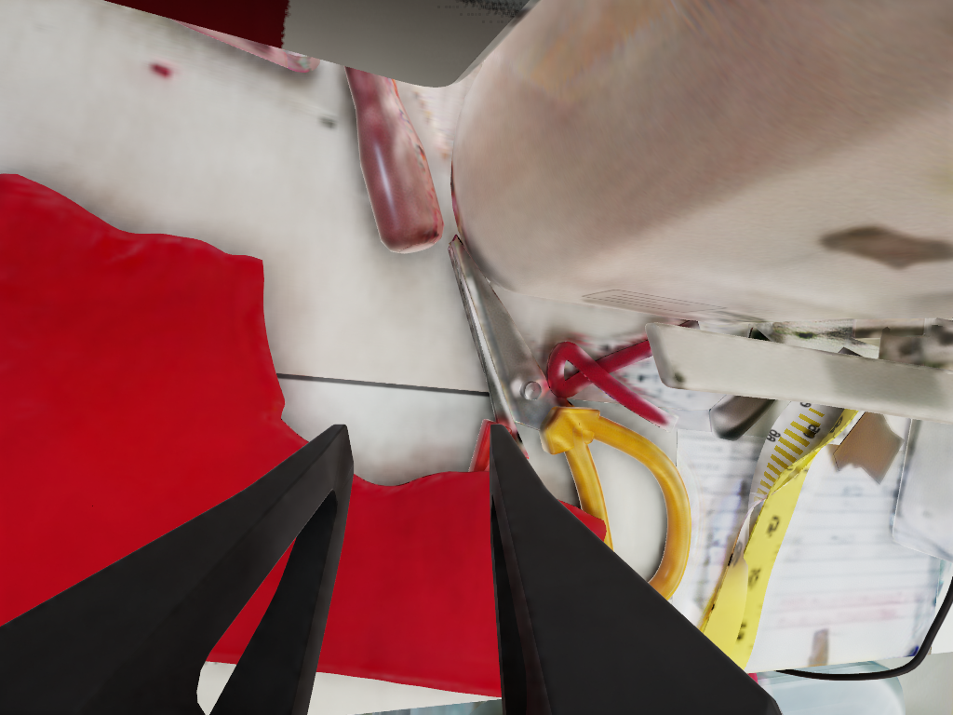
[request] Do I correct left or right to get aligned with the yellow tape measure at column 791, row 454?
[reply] right
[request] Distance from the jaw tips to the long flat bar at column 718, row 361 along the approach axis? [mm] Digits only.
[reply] 17
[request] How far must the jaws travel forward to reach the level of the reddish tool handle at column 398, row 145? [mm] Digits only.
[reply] 80
